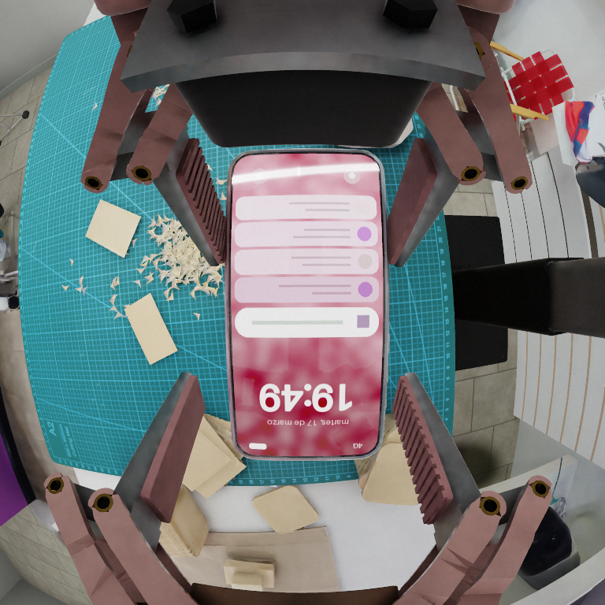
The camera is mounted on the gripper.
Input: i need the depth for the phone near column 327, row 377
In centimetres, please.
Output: The camera is 13.4 cm from the phone near column 327, row 377.
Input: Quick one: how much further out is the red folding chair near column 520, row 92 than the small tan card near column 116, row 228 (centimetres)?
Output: Just about 77.5 cm.
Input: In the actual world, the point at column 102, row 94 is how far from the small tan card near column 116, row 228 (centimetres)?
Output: About 17.9 cm, straight-line.
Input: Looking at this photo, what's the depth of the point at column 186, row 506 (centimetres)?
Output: Its depth is about 23.4 cm.
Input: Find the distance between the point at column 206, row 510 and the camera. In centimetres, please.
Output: 25.4 cm or so.
